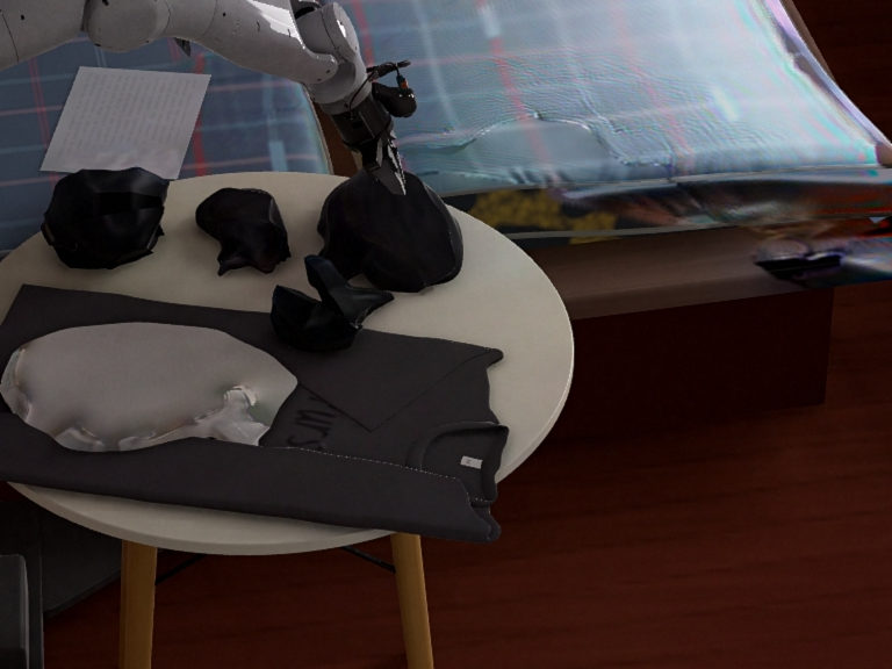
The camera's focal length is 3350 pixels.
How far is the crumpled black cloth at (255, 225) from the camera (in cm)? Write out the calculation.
Actual size: about 9.8 cm
Endpoints: (219, 241), (282, 215)
Size in pixels = sqrt((282 - 219)^2 + (241 - 215)^2) = 68 px
Distance from the camera = focal length * actual size / size in pixels = 3350 * 9.8 / 68 = 482.8 cm
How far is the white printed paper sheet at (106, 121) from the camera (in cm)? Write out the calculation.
Actual size: about 20.9 cm
Endpoints: (60, 118), (193, 127)
Size in pixels = sqrt((193 - 60)^2 + (127 - 118)^2) = 133 px
Distance from the camera = focal length * actual size / size in pixels = 3350 * 20.9 / 133 = 526.4 cm
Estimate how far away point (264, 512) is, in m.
4.092
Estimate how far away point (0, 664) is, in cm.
482.4
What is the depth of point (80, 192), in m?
4.490
